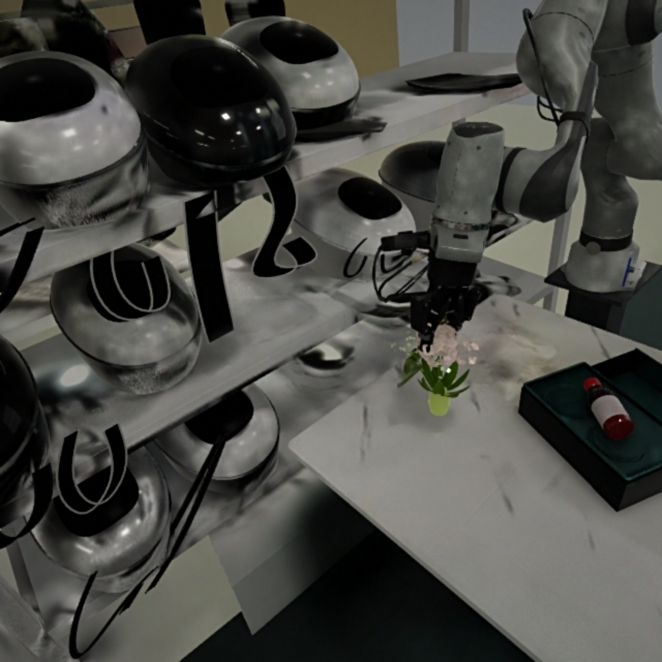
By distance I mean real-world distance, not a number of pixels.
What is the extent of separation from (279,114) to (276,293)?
638mm

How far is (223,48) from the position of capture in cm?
103.7

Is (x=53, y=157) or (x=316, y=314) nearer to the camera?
(x=53, y=157)

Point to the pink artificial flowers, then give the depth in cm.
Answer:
(437, 403), 91.1 cm

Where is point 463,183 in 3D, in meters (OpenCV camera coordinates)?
(0.185, -0.205, 0.709)

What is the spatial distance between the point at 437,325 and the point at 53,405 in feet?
3.151

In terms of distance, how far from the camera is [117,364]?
1159 mm

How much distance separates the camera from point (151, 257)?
4.234ft

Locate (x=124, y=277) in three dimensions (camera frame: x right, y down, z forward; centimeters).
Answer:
(-48.2, -12.5, 119.2)

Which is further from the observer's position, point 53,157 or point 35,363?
point 35,363

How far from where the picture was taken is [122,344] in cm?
112.7

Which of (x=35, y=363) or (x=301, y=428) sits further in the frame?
(x=301, y=428)

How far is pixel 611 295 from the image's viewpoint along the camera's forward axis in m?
1.255

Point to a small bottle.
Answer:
[604, 403]

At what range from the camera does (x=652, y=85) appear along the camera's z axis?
100.5 centimetres

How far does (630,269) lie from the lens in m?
1.267

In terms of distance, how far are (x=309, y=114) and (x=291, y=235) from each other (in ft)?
2.272

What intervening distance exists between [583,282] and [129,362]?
43.81 inches

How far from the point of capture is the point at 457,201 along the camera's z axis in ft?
2.378
